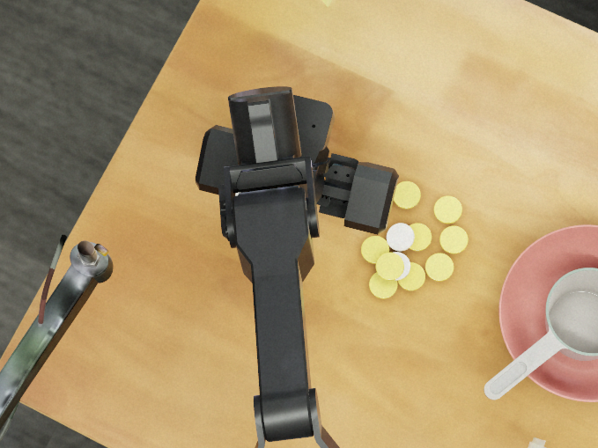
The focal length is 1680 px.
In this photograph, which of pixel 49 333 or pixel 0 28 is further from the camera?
pixel 0 28

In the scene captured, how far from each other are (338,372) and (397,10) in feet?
1.260

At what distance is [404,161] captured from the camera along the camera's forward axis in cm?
170.9

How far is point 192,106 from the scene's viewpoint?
1.742 metres

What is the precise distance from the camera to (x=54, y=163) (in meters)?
2.533

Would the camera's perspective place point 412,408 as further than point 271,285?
Yes

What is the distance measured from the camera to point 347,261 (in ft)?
5.545

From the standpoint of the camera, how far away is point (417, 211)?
5.563ft

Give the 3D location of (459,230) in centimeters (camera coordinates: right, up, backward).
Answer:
(16.0, -0.6, -168.3)

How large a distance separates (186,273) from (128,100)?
2.915 feet

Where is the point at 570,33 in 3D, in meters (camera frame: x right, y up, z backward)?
(0.279, 0.196, -1.724)

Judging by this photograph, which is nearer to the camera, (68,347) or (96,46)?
(68,347)

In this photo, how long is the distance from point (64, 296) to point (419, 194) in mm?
448

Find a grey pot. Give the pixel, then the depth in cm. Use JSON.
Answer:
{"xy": [579, 333], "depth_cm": 164.4}

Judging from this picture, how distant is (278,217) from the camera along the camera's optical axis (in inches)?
54.98

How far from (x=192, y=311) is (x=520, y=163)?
363 mm

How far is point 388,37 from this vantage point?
5.710ft

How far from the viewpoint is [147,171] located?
1.730 metres
